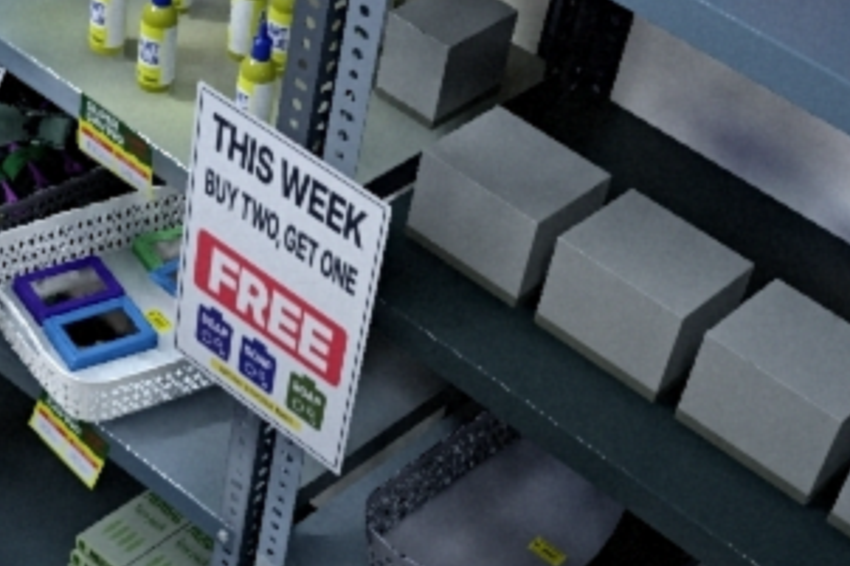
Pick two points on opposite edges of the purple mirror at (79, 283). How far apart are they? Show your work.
True size ≈ 10.3 cm
Edge pixels: (25, 299), (112, 274)
Size in the image = √((112 − 25)² + (299 − 274)²) = 91 px
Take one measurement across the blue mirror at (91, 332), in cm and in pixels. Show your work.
True size ≈ 10.5 cm
Edge pixels: (56, 343), (146, 316)
Size in the image = √((146 − 56)² + (343 − 316)²) = 94 px
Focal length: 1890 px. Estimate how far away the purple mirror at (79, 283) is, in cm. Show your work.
Depth = focal length × true size ÷ size in the image = 1890 × 10.3 ÷ 91 = 213.9 cm
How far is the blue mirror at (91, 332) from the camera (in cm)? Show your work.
Depth = focal length × true size ÷ size in the image = 1890 × 10.5 ÷ 94 = 211.1 cm
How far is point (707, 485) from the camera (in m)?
1.42
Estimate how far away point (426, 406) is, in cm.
201.4
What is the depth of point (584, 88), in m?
1.78
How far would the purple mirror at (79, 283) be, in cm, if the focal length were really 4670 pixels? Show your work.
Depth = focal length × true size ÷ size in the image = 4670 × 10.3 ÷ 91 = 528.6 cm
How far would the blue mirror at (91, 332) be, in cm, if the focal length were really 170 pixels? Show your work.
Depth = focal length × true size ÷ size in the image = 170 × 10.5 ÷ 94 = 19.0 cm
